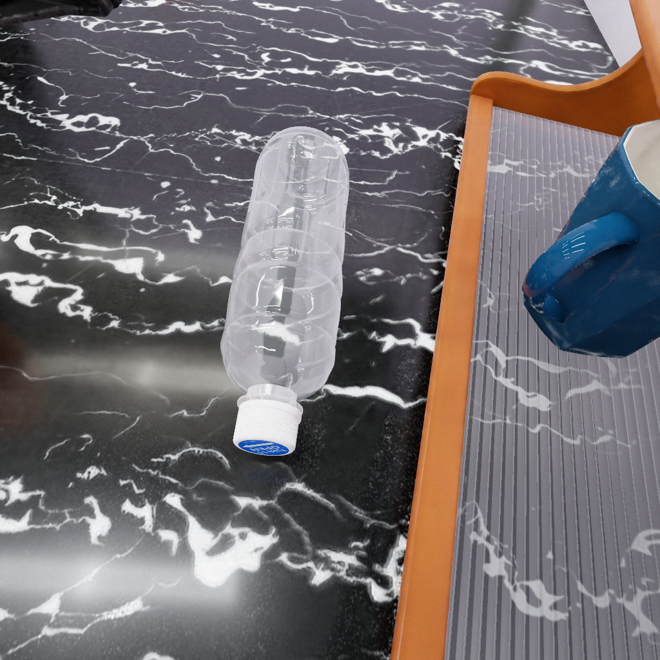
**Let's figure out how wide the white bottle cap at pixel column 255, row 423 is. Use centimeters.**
Approximately 3.0cm

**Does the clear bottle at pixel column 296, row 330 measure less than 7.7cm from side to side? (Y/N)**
Y

